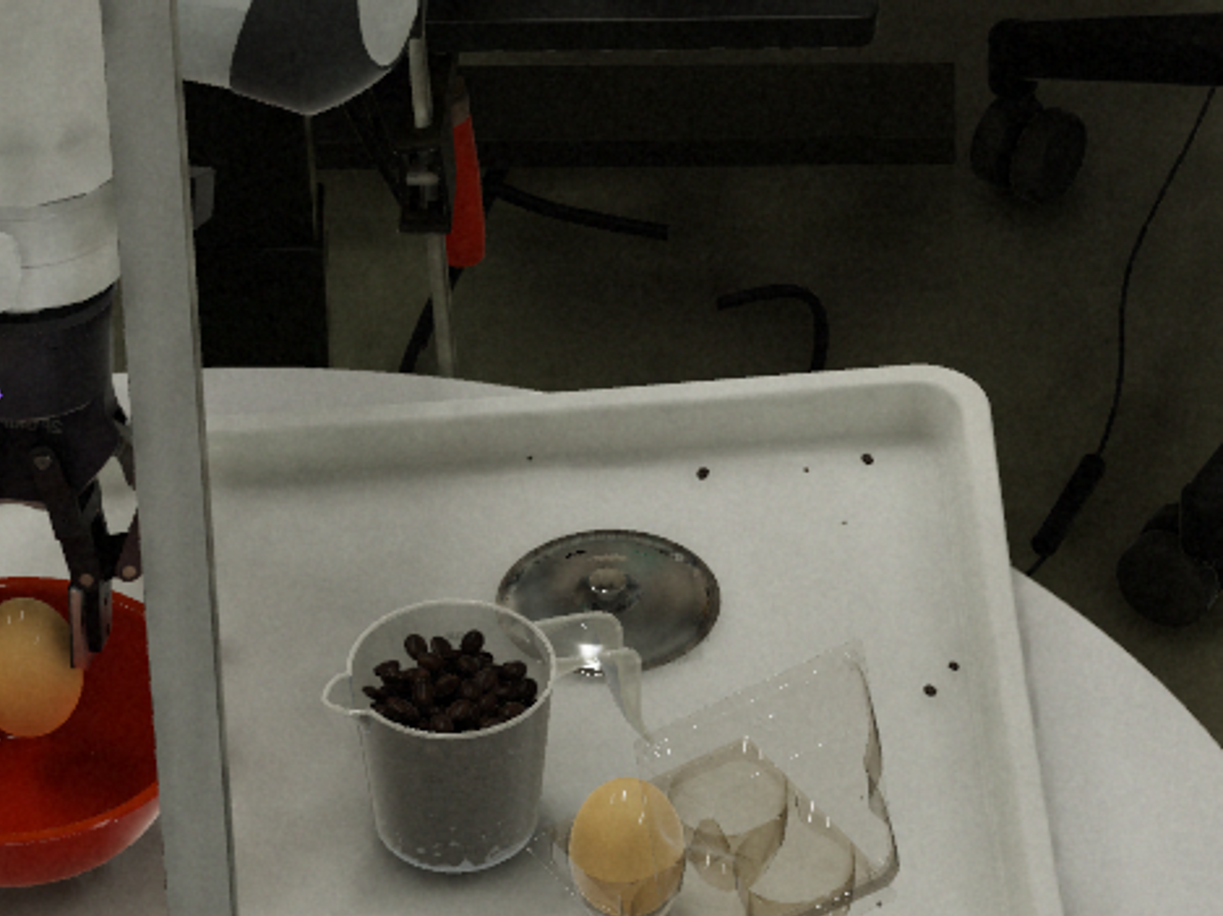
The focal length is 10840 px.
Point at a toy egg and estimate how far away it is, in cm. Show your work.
Pixel: (14, 648)
Edges: (3, 602), (44, 733)
Apparent size = √((44 − 3)² + (733 − 602)²) = 137 px
True size ≈ 5.6 cm
Distance from the camera = focal length × true size / apparent size = 10840 × 5.6 / 137 = 443.1 cm
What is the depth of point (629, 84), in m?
5.773
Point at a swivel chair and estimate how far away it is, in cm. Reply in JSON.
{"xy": [1044, 53], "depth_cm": 569.9}
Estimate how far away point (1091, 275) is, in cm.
570.5
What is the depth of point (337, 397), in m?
4.550
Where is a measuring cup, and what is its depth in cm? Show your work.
Pixel: (447, 805)
Edges: (447, 600), (539, 816)
Apparent size = √((539 − 447)² + (816 − 600)²) = 235 px
True size ≈ 9.3 cm
Distance from the camera = focal length × true size / apparent size = 10840 × 9.3 / 235 = 429.0 cm
